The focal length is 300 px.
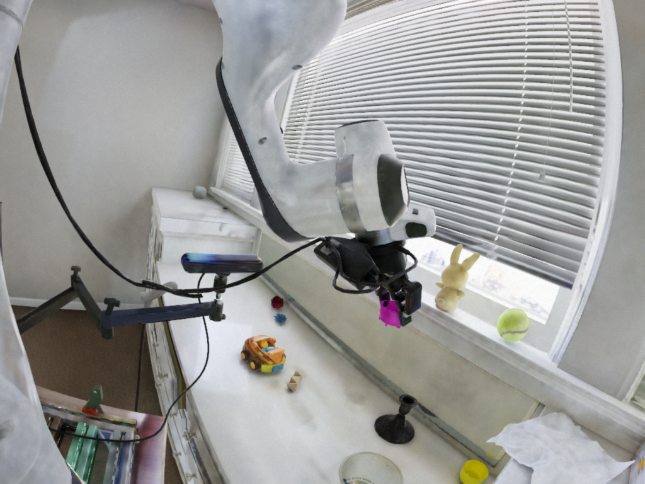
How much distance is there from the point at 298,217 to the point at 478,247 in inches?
15.69

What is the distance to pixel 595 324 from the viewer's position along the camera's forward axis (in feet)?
1.08

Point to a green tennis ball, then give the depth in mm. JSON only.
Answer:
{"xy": [516, 326], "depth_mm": 432}

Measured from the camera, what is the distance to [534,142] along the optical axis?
45.1 cm

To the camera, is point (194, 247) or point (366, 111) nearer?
point (366, 111)

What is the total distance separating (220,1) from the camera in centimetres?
16.7

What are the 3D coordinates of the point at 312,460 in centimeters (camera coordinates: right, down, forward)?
(-1.9, 40.3, 44.7)

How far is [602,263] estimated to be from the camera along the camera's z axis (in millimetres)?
332

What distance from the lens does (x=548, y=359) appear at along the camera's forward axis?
0.40 meters

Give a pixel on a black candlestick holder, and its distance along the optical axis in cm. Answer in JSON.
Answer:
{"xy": [401, 427], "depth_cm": 54.7}

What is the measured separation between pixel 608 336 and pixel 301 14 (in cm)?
58.9

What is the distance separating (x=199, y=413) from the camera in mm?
491

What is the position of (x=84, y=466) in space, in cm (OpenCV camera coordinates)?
(-36.9, 34.7, 26.1)

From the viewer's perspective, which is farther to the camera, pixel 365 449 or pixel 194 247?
pixel 194 247

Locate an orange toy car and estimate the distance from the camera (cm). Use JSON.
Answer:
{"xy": [266, 348], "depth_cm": 72.0}

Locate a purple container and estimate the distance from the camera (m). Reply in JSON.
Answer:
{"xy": [391, 317], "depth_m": 0.515}

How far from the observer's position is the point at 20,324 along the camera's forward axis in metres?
0.34

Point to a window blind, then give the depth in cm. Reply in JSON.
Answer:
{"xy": [492, 209], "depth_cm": 53.0}

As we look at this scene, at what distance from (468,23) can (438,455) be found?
101.9 cm

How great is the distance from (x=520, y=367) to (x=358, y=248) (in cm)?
36.6

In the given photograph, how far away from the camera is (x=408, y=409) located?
1.779 feet

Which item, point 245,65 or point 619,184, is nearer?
point 245,65

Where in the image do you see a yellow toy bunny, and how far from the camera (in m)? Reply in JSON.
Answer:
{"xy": [444, 303], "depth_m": 0.547}
